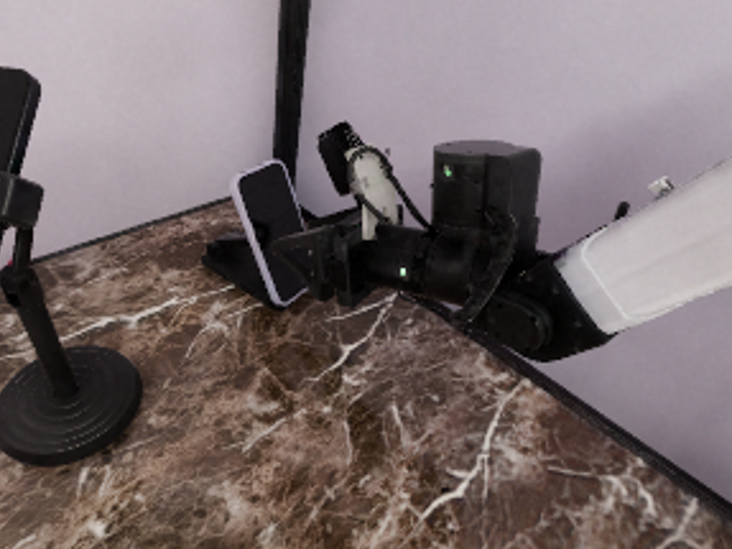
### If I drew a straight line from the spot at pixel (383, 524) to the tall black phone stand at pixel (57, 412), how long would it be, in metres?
Approximately 0.278 metres.

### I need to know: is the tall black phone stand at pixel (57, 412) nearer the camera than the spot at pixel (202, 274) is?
Yes.

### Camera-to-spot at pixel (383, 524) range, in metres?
Approximately 0.347 metres.

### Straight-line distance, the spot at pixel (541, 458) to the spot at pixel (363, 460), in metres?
Approximately 0.169 metres.

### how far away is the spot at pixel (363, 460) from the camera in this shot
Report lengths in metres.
Approximately 0.384 metres.

